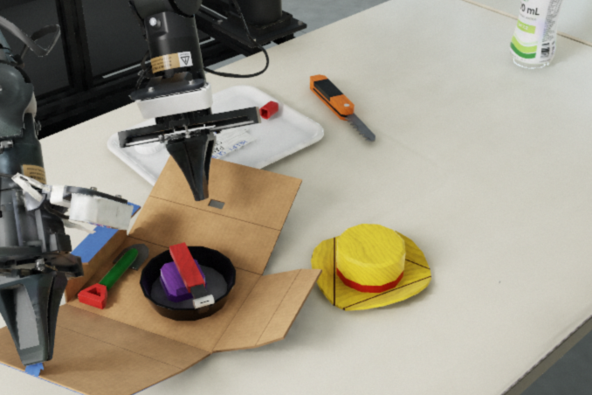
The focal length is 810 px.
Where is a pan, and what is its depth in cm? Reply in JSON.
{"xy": [151, 285], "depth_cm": 88.2}
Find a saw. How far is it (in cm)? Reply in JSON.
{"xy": [340, 102], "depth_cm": 118.0}
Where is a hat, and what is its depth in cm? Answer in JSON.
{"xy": [351, 256], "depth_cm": 86.1}
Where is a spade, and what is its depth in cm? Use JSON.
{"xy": [122, 262], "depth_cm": 89.9}
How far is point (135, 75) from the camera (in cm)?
134.2
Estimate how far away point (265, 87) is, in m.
1.264
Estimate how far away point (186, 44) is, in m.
0.893
